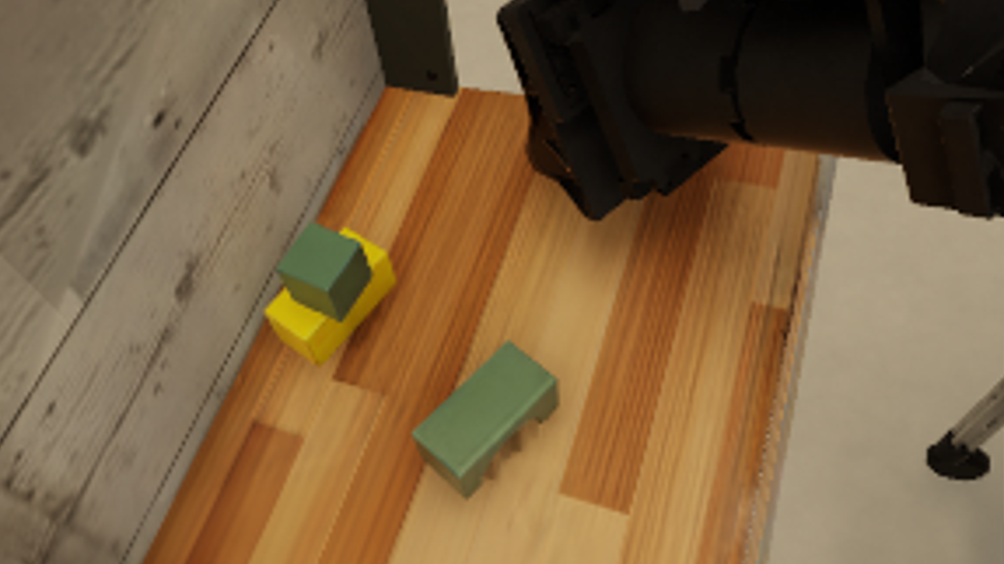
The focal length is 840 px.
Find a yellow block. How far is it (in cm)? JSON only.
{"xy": [313, 334], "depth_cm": 39.2}
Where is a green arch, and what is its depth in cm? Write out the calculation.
Location: (456, 425)
Edge pixels: (434, 472), (541, 364)
Span in pixels = sqrt((541 - 434)^2 + (472 - 364)^2) = 152 px
Actual span ≈ 6.5 cm
Depth = focal length * actual span / span in pixels = 840 * 6.5 / 152 = 35.9 cm
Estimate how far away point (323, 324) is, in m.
0.394
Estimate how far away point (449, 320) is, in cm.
41.7
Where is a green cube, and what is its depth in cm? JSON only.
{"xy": [327, 285], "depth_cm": 36.7}
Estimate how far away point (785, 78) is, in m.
0.259
